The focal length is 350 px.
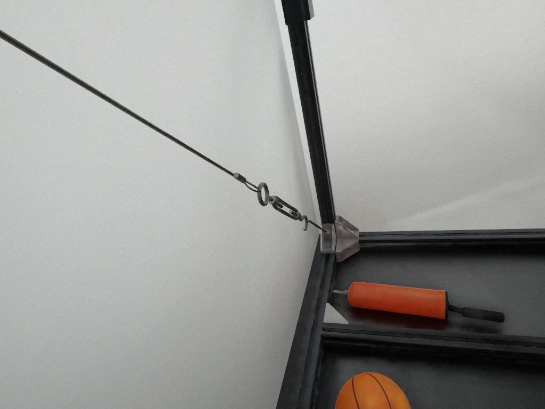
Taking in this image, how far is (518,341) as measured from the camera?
1.129ft

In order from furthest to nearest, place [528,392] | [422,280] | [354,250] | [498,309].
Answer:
[354,250] → [422,280] → [498,309] → [528,392]

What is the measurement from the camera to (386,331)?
0.39m

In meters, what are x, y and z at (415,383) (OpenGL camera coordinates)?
(0.143, -0.178, -0.352)

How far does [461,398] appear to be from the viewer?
33.2 cm

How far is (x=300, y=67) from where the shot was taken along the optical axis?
16.00 inches

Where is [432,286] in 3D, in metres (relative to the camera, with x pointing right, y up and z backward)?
(0.203, -0.103, -0.448)

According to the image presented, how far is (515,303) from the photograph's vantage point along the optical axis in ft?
1.32

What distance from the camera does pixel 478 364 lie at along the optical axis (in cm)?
35.4

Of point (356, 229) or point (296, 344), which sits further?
point (356, 229)

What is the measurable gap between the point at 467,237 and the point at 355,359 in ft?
0.76

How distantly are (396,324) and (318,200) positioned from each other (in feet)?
0.62

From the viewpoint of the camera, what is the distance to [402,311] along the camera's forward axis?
0.41 metres

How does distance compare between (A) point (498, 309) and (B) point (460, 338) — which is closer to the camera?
(B) point (460, 338)

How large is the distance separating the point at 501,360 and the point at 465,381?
0.04 meters

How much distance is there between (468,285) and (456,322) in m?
0.06

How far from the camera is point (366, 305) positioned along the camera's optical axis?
0.43m
